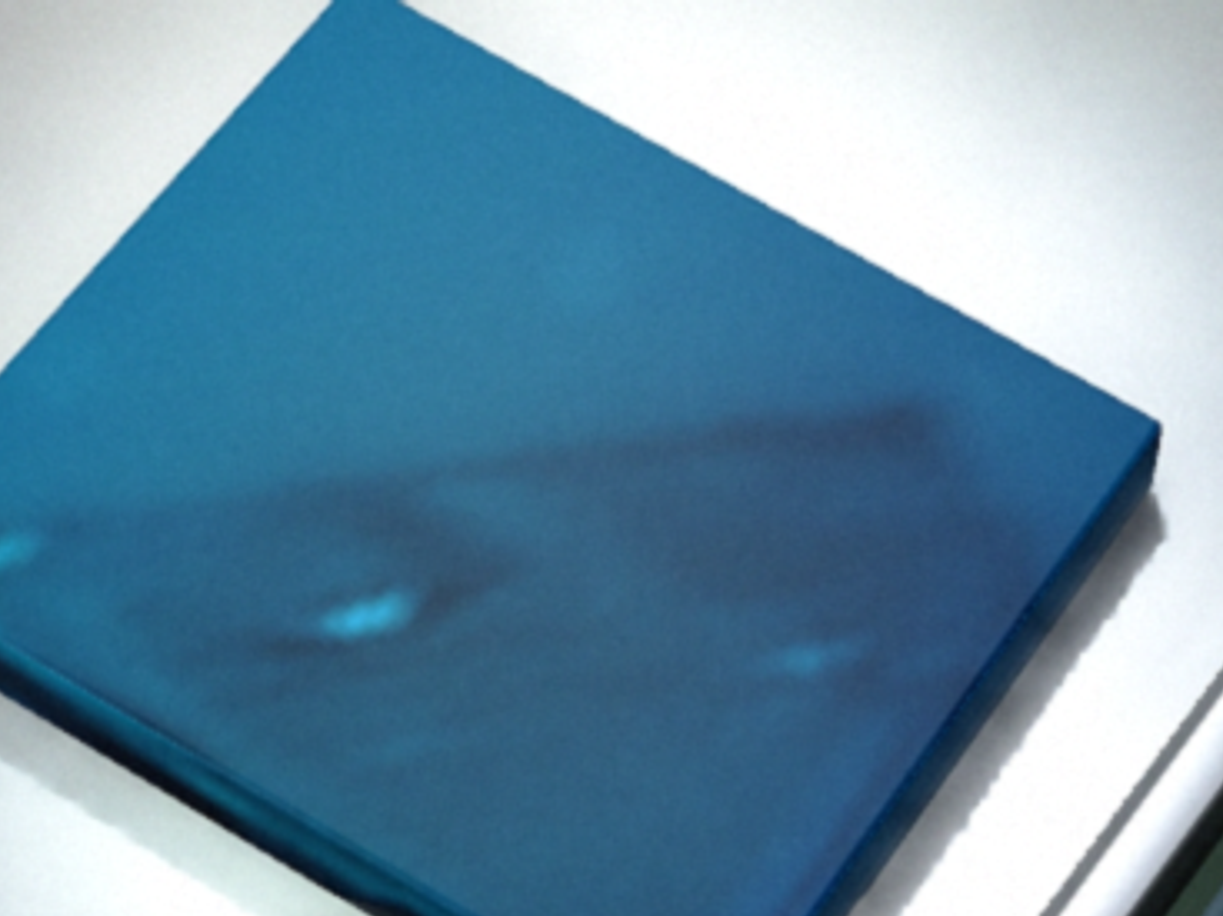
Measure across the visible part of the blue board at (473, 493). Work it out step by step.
Physical size ≈ 41.0 cm
Endpoints: (96, 265), (946, 779)
Size in the image = √((946 − 96)² + (779 − 265)²) = 993 px
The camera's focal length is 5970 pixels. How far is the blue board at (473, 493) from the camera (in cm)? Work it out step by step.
Distance = focal length × physical size / size in the image = 5970 × 41.0 / 993 = 246.5 cm
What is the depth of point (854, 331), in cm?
239.2
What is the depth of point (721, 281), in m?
2.406
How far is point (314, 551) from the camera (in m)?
2.333
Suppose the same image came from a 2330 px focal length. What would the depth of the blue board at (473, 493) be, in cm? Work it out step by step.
Distance = focal length × physical size / size in the image = 2330 × 41.0 / 993 = 96.2 cm
